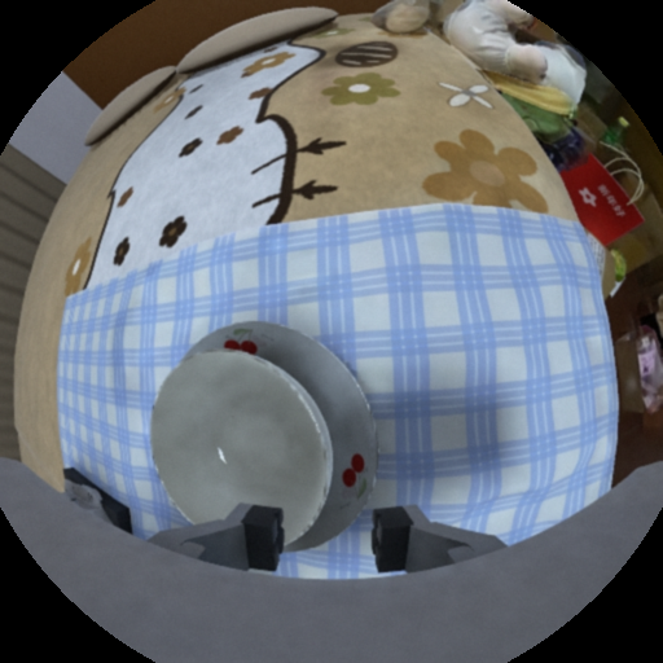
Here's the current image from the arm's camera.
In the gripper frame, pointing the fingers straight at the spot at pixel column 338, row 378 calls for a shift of 0.006 meters to the right and 0.057 meters up.
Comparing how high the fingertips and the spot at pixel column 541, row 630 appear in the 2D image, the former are higher.
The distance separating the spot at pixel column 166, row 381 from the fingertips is 0.146 meters.
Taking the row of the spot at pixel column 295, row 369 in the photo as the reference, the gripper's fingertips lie below it.
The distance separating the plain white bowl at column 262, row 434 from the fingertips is 0.131 meters.
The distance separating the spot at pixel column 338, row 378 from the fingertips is 0.113 meters.
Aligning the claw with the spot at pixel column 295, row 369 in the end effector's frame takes 0.027 meters to the left and 0.065 meters up.
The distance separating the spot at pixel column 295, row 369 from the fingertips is 0.136 meters.
